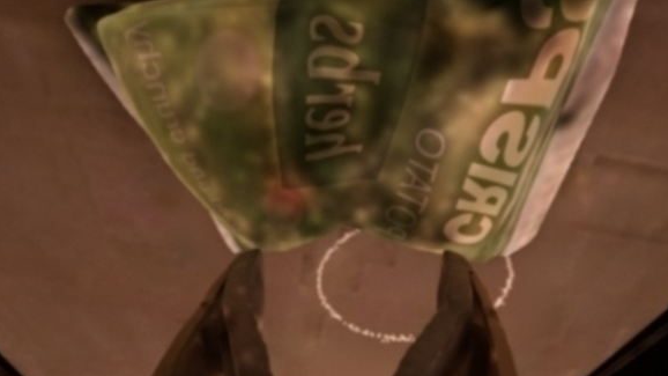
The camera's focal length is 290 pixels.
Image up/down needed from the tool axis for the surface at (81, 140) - Up.
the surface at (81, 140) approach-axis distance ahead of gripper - 2.6 cm.
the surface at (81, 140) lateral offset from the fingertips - 15.6 cm left.
